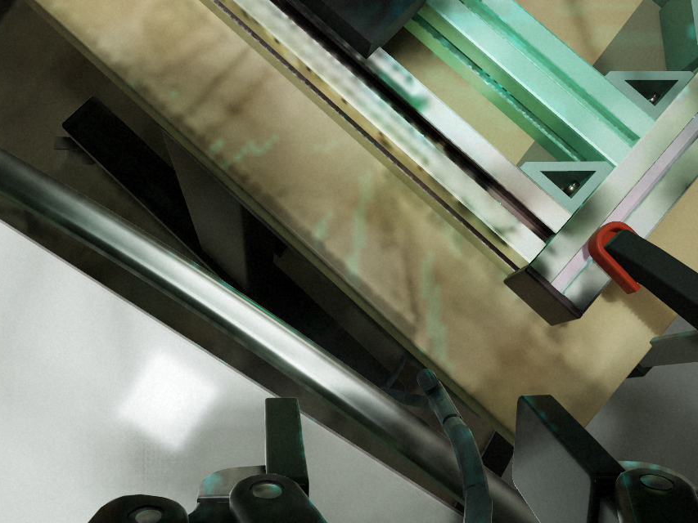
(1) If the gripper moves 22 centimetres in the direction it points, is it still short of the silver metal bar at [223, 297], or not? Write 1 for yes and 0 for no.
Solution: 0
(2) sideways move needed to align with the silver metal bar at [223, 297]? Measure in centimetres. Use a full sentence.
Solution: To line the gripper up with the silver metal bar at [223, 297], it needs to move 4.7 centimetres left.
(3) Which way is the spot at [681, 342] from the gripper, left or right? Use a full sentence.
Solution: Relative to the gripper, the spot at [681, 342] is on the right.
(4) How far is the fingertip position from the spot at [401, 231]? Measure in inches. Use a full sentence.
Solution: The Euclidean distance from the gripper fingertips to the spot at [401, 231] is 11.0 inches.
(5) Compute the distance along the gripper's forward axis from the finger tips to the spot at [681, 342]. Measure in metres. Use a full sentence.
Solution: Ignoring sideways offset, the spot at [681, 342] is ahead of the fingertips along the tool axis by 0.220 metres.
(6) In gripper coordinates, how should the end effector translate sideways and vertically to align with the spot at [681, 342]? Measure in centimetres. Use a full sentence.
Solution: The in-plane displacement from the gripper axis to the spot at [681, 342] amounts to 19.4 centimetres right and 5.8 centimetres down.
